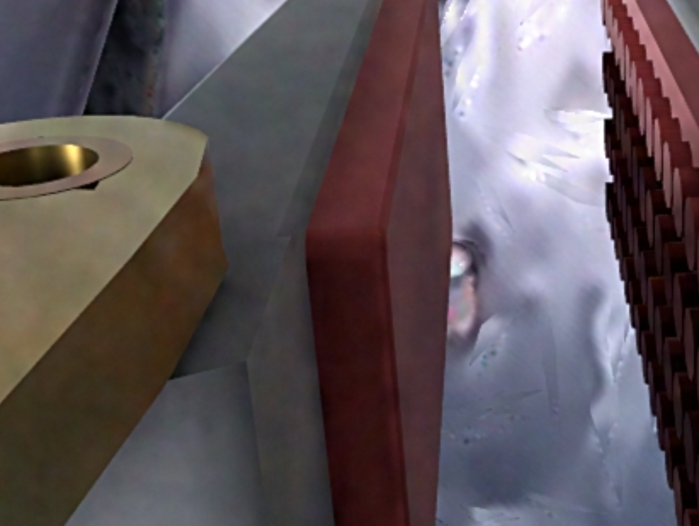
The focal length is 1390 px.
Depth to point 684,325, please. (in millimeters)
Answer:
The depth is 60 millimetres.
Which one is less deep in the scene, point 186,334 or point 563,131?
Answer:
Point 186,334 is the nearer one.
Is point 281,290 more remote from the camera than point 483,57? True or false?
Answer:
false
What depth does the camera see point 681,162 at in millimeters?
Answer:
About 62 millimetres from the camera.
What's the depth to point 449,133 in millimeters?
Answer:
234 millimetres, roughly.
